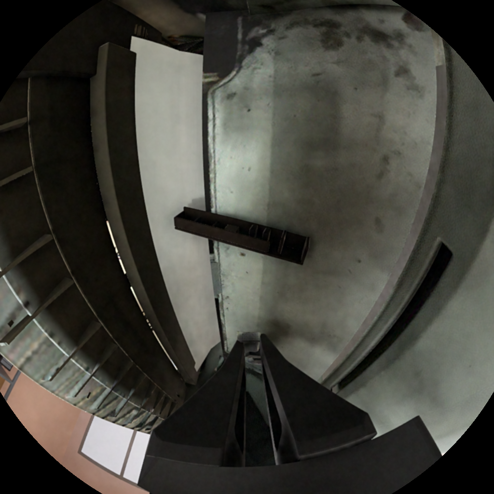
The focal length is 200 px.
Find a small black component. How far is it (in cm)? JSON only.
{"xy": [298, 243], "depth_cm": 8.6}
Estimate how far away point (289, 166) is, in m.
0.075
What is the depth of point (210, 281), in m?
0.149
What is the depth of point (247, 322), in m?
0.140
